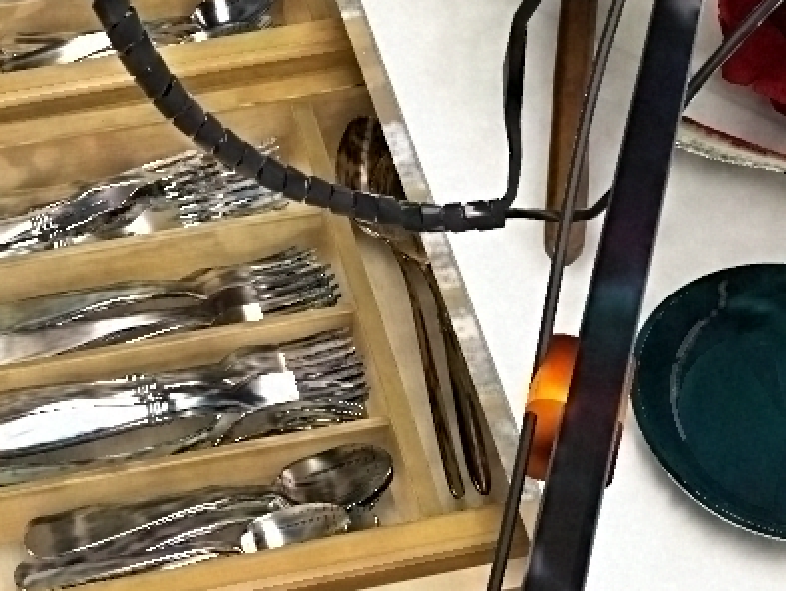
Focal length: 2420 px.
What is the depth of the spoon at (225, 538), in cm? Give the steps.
Actual size: about 14.9 cm
Edges: (26, 578), (347, 514)
Size in the image = sqrt((347 - 26)^2 + (578 - 514)^2) = 327 px
Distance from the camera = focal length * actual size / size in the image = 2420 * 14.9 / 327 = 110.3 cm
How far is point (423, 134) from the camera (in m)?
1.046
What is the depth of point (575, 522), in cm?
54.8
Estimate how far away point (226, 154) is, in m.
0.786
